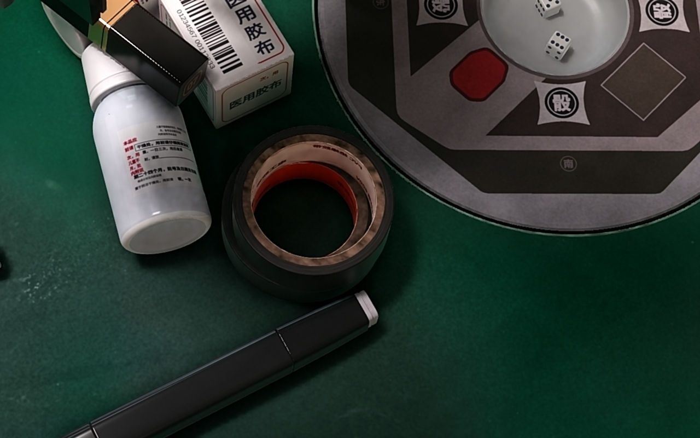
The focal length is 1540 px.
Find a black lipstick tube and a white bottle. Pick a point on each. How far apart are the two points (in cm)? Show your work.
Black lipstick tube: at (131, 46), depth ≈ 56.6 cm
White bottle: at (154, 134), depth ≈ 57.0 cm
Gap in the image plane ≈ 3.3 cm
Depth gap = 57.0 − 56.6 = 0.4 cm
Total distance = √(gap in the image plane² + depth gap²) = √(3.3² + 0.4²) = 3.3 cm
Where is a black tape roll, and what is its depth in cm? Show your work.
Position in the image: (342, 154)
Edge pixels: (313, 125), (313, 291)
Size in pixels = 291 − 125 = 166 px
Real size ≈ 6.2 cm
Depth = focal length × real size / size in pixels = 1540 × 6.2 / 166 = 57.5 cm
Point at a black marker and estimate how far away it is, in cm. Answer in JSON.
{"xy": [197, 399], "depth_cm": 55.3}
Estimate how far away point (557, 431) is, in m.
0.576
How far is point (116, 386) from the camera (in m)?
0.570
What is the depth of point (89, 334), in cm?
57.6
